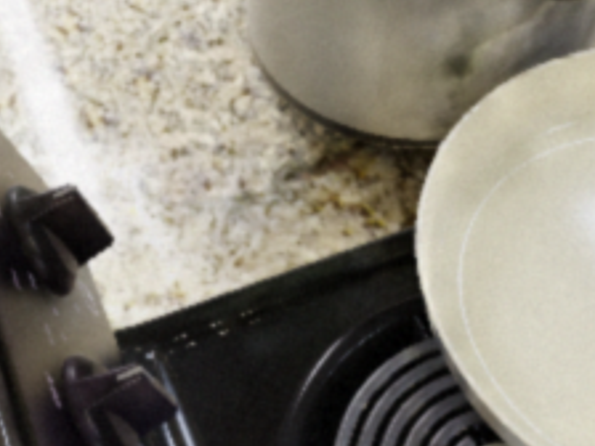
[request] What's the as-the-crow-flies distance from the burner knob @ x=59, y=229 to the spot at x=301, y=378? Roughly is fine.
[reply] around 25 cm
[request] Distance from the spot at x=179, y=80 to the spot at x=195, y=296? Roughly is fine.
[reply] around 19 cm
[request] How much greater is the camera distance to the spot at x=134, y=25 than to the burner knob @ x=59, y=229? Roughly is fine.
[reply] around 43 cm
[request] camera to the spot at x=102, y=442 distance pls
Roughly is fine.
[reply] around 28 cm
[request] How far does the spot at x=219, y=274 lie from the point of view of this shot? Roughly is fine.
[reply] around 64 cm
